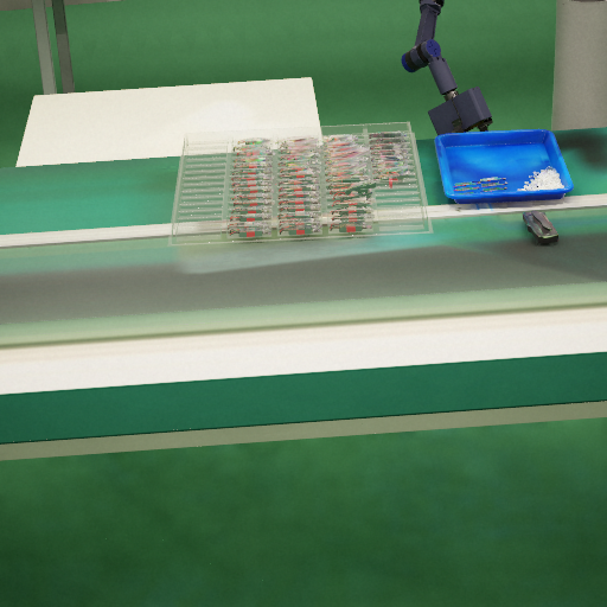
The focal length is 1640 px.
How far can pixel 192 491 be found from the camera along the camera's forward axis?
3.724 meters

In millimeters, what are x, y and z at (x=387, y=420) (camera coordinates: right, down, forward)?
(130, 182, 2558)

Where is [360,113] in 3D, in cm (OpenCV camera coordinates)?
(20.1, -66.7, 574.9)

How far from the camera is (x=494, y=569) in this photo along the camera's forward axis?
341.4cm

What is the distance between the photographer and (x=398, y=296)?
9.514 ft

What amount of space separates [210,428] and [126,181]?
3.288 feet

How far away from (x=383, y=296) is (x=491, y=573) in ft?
2.595

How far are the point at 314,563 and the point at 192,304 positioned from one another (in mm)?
797

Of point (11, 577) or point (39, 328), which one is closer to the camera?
point (39, 328)

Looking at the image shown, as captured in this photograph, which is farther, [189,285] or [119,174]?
[119,174]

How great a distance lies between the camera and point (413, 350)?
8.953 feet

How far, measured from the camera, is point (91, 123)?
12.427ft

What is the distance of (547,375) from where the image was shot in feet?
8.648

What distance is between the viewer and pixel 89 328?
285.1 centimetres

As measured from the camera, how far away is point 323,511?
11.905 feet

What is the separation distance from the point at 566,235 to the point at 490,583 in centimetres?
76.4

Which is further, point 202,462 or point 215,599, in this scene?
point 202,462
